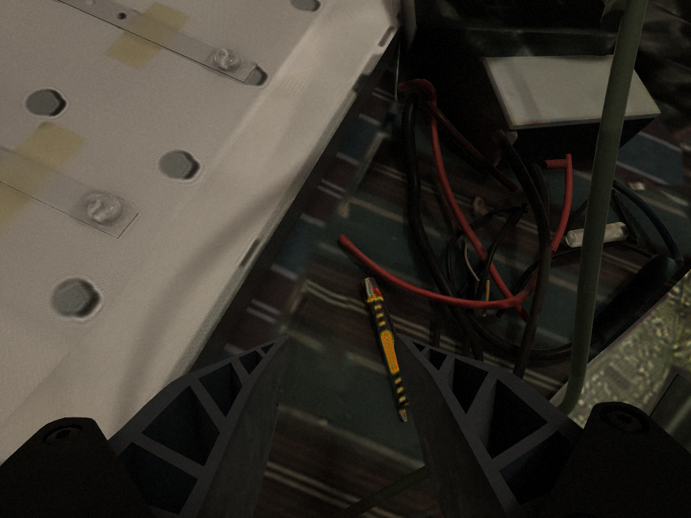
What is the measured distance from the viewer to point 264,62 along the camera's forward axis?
0.25m

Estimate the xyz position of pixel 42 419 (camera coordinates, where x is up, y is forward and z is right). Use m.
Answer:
(-0.059, 0.153, -0.111)

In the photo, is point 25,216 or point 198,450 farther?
point 25,216

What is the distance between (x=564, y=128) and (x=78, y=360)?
9.95 inches

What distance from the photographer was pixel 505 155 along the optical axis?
7.94 inches

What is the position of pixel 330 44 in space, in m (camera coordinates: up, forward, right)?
(0.128, 0.249, -0.009)

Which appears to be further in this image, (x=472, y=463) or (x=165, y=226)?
(x=165, y=226)

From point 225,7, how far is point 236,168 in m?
0.12

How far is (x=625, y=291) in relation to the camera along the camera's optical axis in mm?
207

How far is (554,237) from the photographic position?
0.22 metres

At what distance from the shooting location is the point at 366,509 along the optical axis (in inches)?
5.90

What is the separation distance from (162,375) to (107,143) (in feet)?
0.42

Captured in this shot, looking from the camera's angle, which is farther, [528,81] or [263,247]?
[528,81]

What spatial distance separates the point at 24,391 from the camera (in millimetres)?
159

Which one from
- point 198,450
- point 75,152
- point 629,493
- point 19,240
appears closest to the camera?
point 629,493

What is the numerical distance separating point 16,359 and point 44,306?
2.3cm

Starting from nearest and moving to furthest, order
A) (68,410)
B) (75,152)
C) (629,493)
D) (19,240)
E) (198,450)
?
(629,493)
(198,450)
(68,410)
(19,240)
(75,152)

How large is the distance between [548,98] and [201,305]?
0.654 feet

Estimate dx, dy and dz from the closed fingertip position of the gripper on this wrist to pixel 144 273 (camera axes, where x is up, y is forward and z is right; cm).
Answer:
(1.7, 6.7, -8.9)

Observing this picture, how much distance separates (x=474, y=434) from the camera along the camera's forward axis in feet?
0.21

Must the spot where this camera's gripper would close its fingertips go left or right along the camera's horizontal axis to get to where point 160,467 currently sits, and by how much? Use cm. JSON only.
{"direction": "left", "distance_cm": 2.7}

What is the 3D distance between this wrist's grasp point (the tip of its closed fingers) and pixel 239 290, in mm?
70

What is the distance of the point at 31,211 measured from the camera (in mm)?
194

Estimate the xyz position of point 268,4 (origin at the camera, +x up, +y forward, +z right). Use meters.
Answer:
(0.161, 0.264, -0.048)

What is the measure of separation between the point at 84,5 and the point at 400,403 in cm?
28.3

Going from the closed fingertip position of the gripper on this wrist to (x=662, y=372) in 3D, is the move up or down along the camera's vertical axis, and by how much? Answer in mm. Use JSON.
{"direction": "down", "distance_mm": 28}

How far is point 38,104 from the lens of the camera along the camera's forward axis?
21.6 cm
